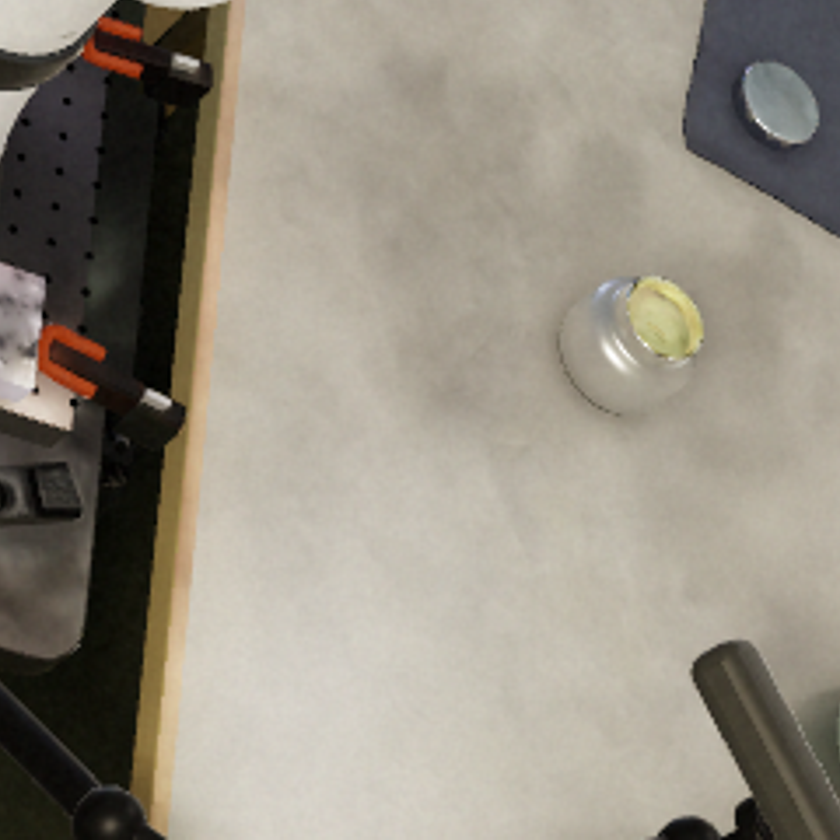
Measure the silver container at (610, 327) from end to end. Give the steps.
Actual span ≈ 9.1 cm
Edges: (581, 393), (683, 290)
Span in pixels = √((683 − 581)² + (393 − 290)²) = 145 px
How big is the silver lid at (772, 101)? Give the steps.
Actual span ≈ 6.3 cm
Edges: (749, 66), (801, 144)
Span in pixels = √((801 − 749)² + (144 − 66)²) = 94 px
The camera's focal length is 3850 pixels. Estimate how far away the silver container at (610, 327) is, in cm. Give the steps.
Depth = focal length × actual span / span in pixels = 3850 × 9.1 / 145 = 241.6 cm
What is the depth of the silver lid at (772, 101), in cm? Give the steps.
Depth = focal length × actual span / span in pixels = 3850 × 6.3 / 94 = 258.0 cm
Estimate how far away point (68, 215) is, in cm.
225.8
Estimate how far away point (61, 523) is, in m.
2.190
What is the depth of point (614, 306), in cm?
238.7
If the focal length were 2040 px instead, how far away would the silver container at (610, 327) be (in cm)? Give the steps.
Depth = focal length × actual span / span in pixels = 2040 × 9.1 / 145 = 128.0 cm
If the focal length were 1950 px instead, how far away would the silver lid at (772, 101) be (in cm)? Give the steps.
Depth = focal length × actual span / span in pixels = 1950 × 6.3 / 94 = 130.7 cm
